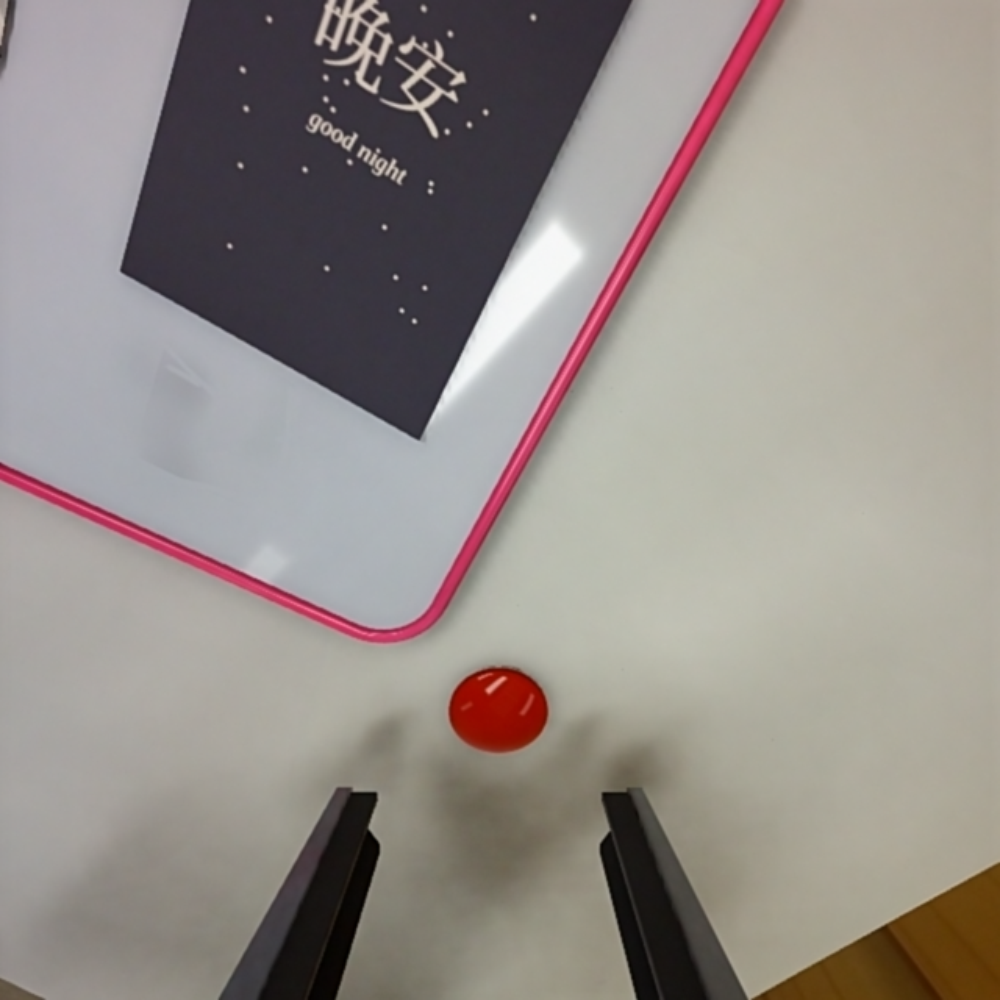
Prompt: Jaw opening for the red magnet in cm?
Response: 3.9 centimeters

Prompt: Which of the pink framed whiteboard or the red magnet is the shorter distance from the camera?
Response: The pink framed whiteboard

